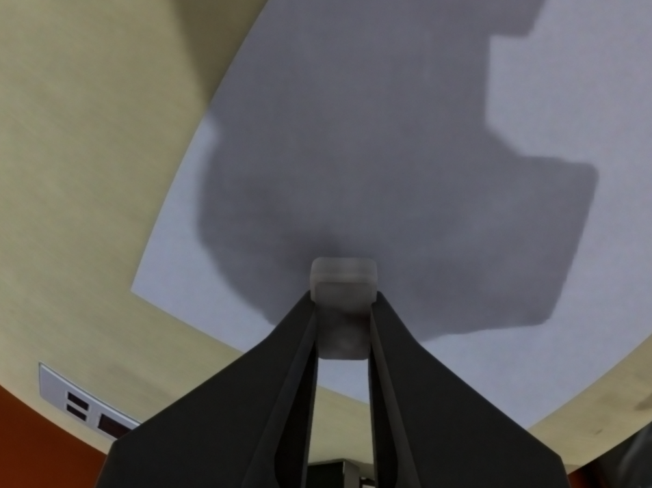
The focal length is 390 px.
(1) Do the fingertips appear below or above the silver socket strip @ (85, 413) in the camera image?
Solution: In the camera image, the fingertips are above the silver socket strip @ (85, 413).
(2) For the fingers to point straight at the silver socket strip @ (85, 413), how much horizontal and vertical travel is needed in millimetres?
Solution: The lateral and vertical move bringing the gripper in line with the silver socket strip @ (85, 413) is 187 mm to the left and 151 mm down.
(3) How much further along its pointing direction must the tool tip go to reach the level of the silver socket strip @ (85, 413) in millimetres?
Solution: The approach-axis offset between the TCP and the silver socket strip @ (85, 413) is 24 mm.
